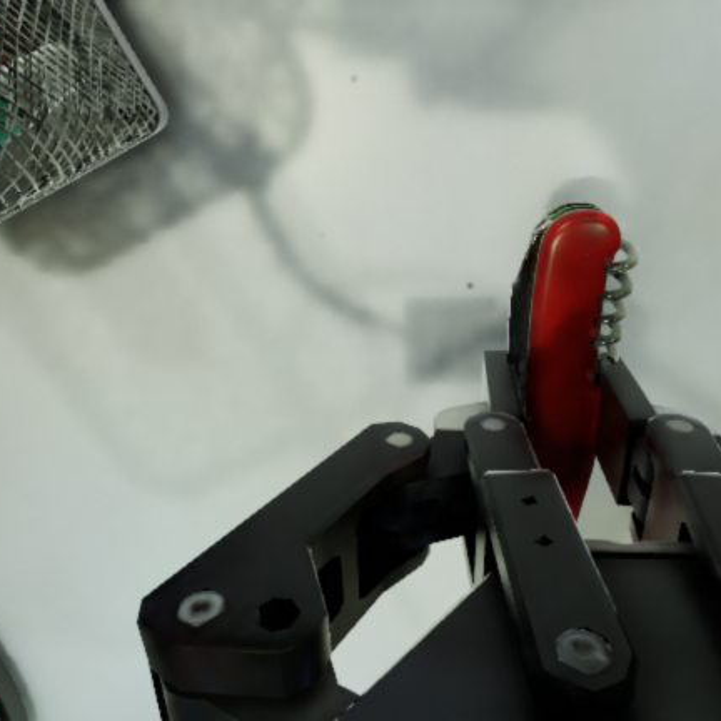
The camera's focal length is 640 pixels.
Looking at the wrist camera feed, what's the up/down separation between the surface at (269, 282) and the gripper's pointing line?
18 millimeters up.

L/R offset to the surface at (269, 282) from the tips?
80 millimeters left.

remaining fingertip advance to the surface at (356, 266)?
34 millimeters.

